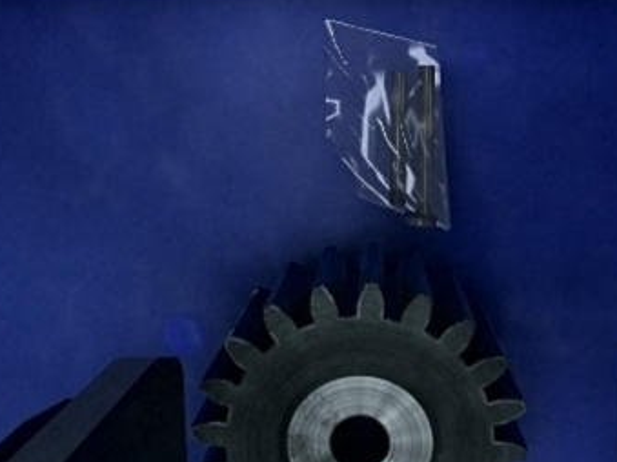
The big gear at (297, 390) and the point at (26, 461) differ in depth, and the closer of them is the point at (26, 461).
Looking through the camera, the point at (126, 402) is about 64 mm away.
The image puts the point at (210, 31) at a depth of 96 mm.
The camera is separated from the point at (488, 330) by 89 mm.
Straight-line distance, the big gear at (297, 390) to the point at (26, 461): 38 mm.
From the point at (24, 19) to the point at (146, 200) it is 38 mm.
